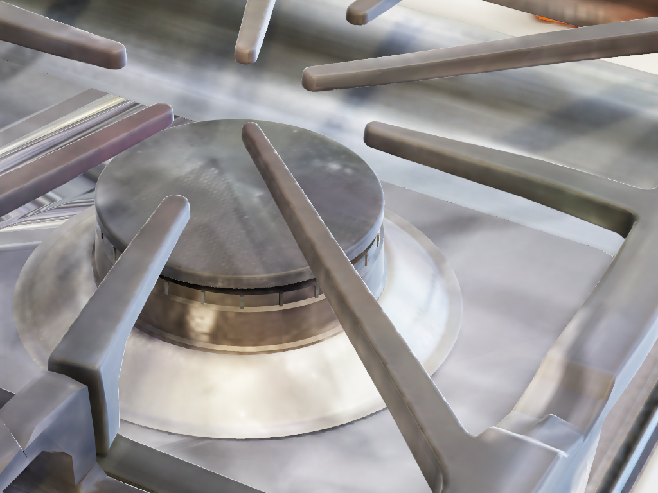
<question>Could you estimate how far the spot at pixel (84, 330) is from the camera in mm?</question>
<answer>365</answer>
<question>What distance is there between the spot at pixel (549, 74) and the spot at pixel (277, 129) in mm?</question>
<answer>110</answer>
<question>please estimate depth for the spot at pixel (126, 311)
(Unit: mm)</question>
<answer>372</answer>
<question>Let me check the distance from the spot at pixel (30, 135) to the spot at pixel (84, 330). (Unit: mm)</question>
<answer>230</answer>
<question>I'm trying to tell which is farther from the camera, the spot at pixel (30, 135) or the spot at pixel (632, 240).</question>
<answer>spot at pixel (30, 135)</answer>
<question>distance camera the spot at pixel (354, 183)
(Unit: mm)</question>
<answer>490</answer>
